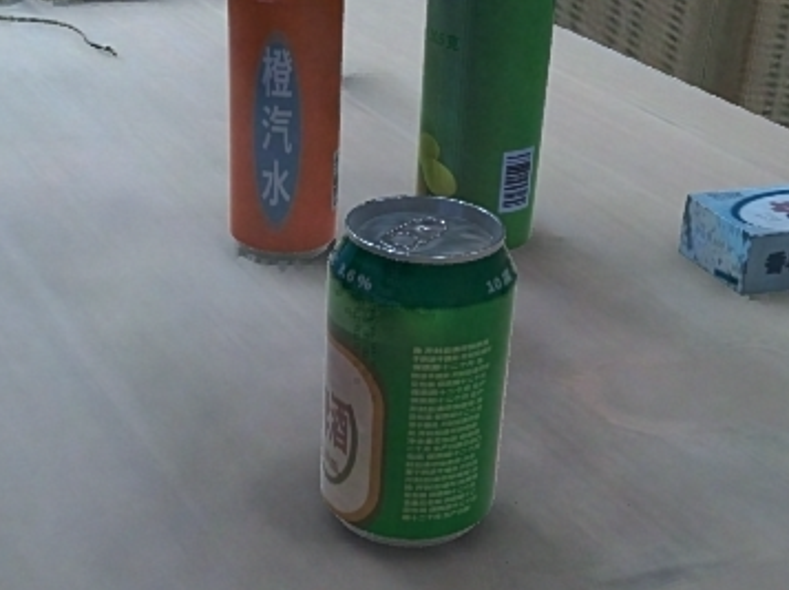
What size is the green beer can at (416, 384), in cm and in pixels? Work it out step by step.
Physical size ≈ 12.6 cm
Endpoints: (409, 545), (426, 194)
Size in the image = √((426 - 409)² + (545 - 194)²) = 351 px
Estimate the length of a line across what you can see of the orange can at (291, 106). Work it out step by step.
Physical size ≈ 5.5 cm
Endpoints: (228, 106), (339, 106)
Size in the image = 339 - 228 = 111 px
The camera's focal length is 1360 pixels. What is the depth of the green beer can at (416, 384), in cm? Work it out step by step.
Depth = focal length × physical size / size in the image = 1360 × 12.6 / 351 = 48.8 cm
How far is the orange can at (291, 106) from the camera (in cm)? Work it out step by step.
Depth = focal length × physical size / size in the image = 1360 × 5.5 / 111 = 67.4 cm
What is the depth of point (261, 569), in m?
0.480
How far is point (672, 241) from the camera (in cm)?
77.2
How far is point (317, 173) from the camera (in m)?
0.689
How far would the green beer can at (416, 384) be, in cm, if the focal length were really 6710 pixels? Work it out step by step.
Depth = focal length × physical size / size in the image = 6710 × 12.6 / 351 = 240.9 cm
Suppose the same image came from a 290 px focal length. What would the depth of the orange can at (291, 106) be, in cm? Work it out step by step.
Depth = focal length × physical size / size in the image = 290 × 5.5 / 111 = 14.4 cm
